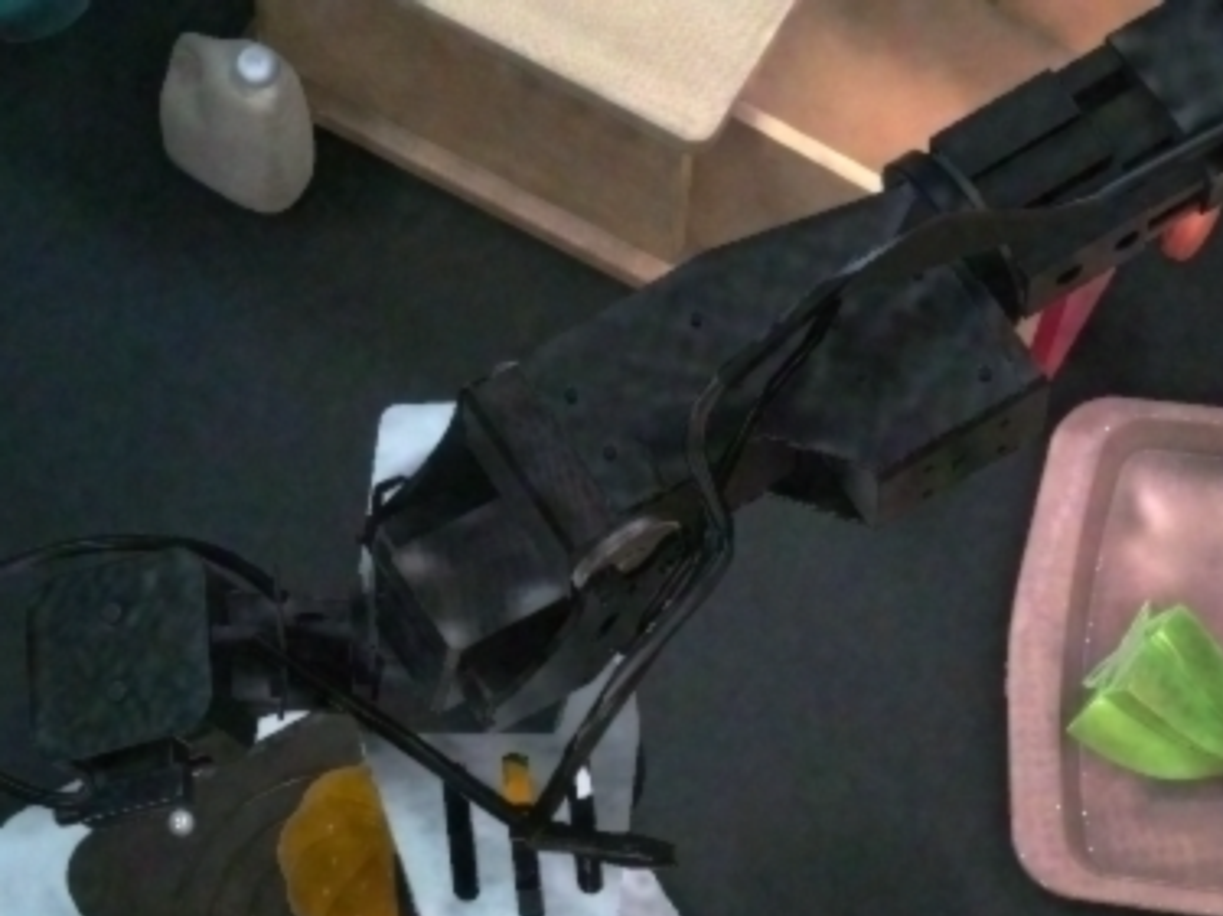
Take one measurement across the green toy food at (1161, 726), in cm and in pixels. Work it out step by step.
True span ~ 4.1 cm
Edges: (1127, 768), (1222, 653)
Span in pixels = sqrt((1222 - 1127)**2 + (768 - 653)**2) = 149 px
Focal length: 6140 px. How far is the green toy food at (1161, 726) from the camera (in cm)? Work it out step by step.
Distance = focal length * true span / span in pixels = 6140 * 4.1 / 149 = 169.0 cm
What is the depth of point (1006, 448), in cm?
137.3
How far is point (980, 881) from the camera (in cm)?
165.7
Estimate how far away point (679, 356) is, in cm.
134.7
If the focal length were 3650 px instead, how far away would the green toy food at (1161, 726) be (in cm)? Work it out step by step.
Distance = focal length * true span / span in pixels = 3650 * 4.1 / 149 = 100.4 cm
